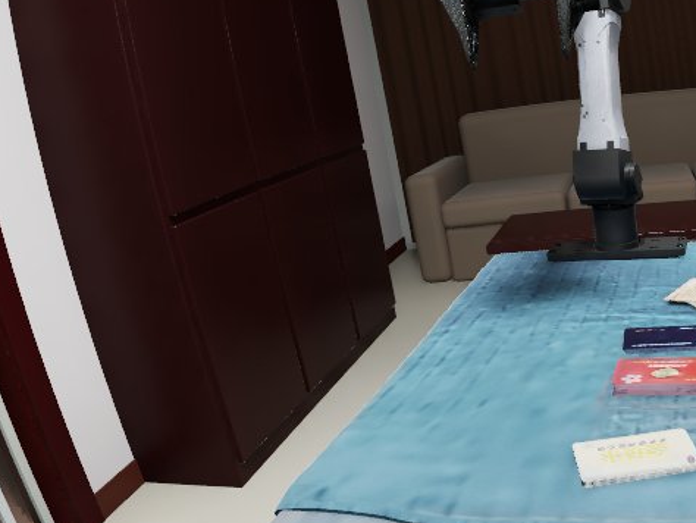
I wonder if the spot at (225, 168) is further away from the camera than the spot at (441, 344). (yes/no)
Answer: yes
Tell me the distance from the viewpoint to the spot at (538, 464). I need it in meters. Digits only.
Answer: 0.48
Has the spot at (265, 149) got more than 1.1 m of space between it and the camera? (yes/no)
Answer: yes
Find the distance between the spot at (40, 228) and the camera. I need it in meters. Digits only.
Answer: 2.01
How far back from the lens is the spot at (596, 309) (meters)? Digits only.
Answer: 0.77
what is distance of the spot at (254, 27) to the camera
I need it in meters. Digits only.
Answer: 2.41
Length of the straight line joining the spot at (254, 27) and the spot at (40, 228) (meters)? Digits only.
Answer: 1.00
How far from the spot at (225, 168) is the spot at (538, 464) (meters)? Digits only.
Answer: 1.83
